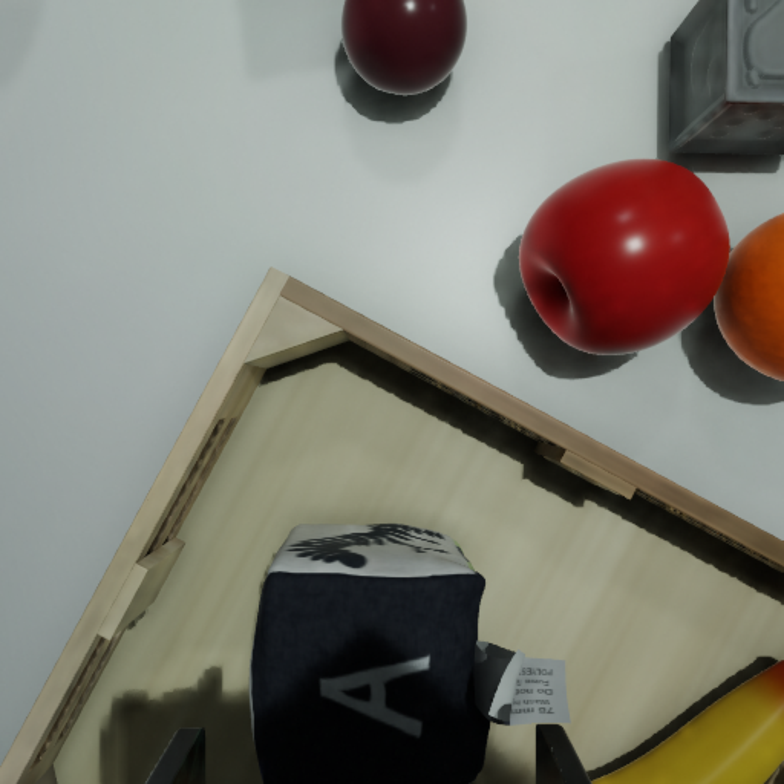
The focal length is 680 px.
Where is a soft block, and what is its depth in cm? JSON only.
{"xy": [372, 666], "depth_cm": 22.6}
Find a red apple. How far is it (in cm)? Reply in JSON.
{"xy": [602, 270], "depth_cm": 23.9}
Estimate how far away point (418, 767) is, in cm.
22.5
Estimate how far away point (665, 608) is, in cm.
30.5
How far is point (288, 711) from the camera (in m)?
0.22
